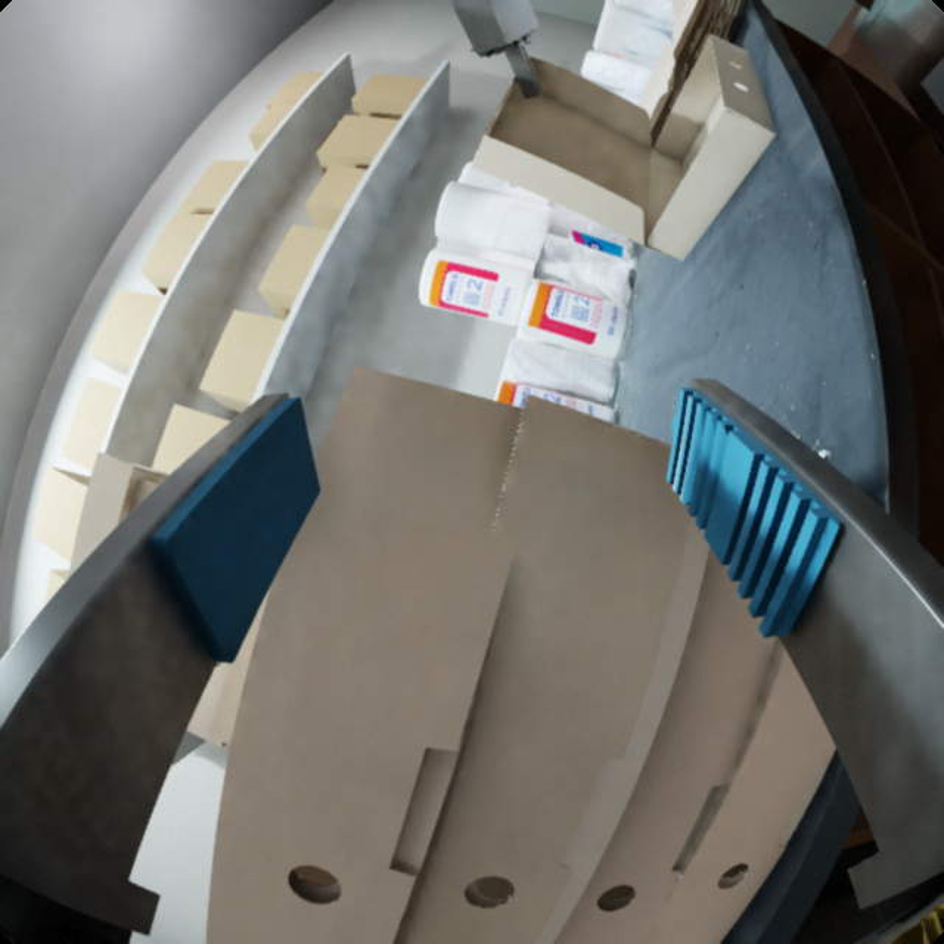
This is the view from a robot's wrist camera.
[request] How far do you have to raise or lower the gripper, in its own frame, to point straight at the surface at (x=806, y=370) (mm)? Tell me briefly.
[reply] You'd move 20 millimeters down.
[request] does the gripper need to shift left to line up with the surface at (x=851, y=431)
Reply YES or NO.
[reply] NO
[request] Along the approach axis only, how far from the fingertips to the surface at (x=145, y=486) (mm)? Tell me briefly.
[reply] Still 240 millimeters.
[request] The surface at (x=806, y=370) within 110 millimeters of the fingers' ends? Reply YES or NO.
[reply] NO
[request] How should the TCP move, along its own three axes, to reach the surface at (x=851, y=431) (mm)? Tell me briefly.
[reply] Shift 200 millimeters right, 34 millimeters down and 96 millimeters forward.
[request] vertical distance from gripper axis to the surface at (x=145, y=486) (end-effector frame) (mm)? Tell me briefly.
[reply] Approximately 158 millimeters down.
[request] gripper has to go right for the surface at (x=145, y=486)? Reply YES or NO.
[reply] NO
